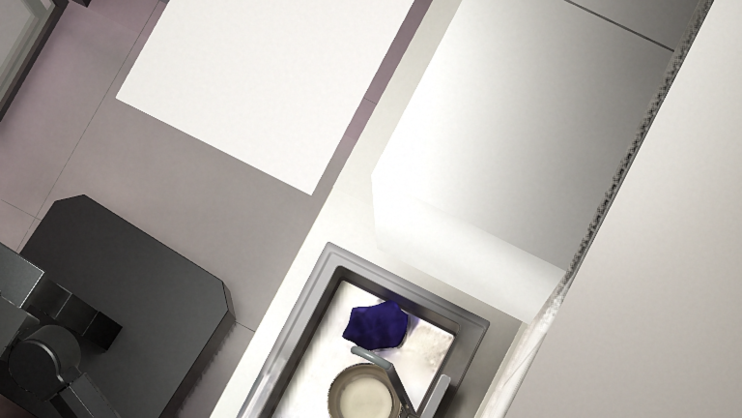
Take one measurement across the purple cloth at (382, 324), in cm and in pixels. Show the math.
Real size ~ 16.7 cm
Edge pixels: (344, 330), (407, 321)
Size in the image = sqrt((407 - 344)**2 + (330 - 321)**2) = 64 px
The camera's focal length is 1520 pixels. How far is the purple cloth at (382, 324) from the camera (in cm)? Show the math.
Depth = focal length * real size / size in the image = 1520 * 16.7 / 64 = 396.6 cm
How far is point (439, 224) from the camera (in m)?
2.501
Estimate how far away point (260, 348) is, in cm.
379.2
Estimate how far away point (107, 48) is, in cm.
477.5
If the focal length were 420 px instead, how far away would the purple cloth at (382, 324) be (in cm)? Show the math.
Depth = focal length * real size / size in the image = 420 * 16.7 / 64 = 109.6 cm
